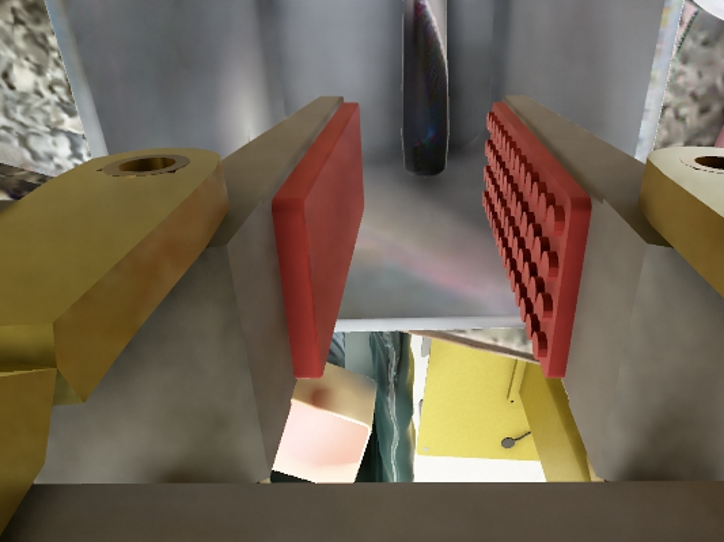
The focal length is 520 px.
Query: Distance from the jaw tips to the spot at <107, 19> along the approach axis?
Result: 1.4 centimeters
Query: In gripper coordinates, how is the spot at <515, 317> offset from the fingertips?
Result: 2.2 centimeters to the right, 3.9 centimeters down, 0.5 centimeters forward
Query: would 5 centimeters of forward travel leave the gripper short of the spot at <451, 189>
Result: Yes
Query: In the wrist camera image, does the gripper need to move up or down to point straight at the spot at <451, 189>?
Result: Down
Query: Horizontal and vertical move so the jaws point at the spot at <107, 19>?
Result: 6.2 centimeters to the left, 2.4 centimeters up
Query: Which way must you shift to be aligned with the spot at <451, 189>: left or right?
Result: Right
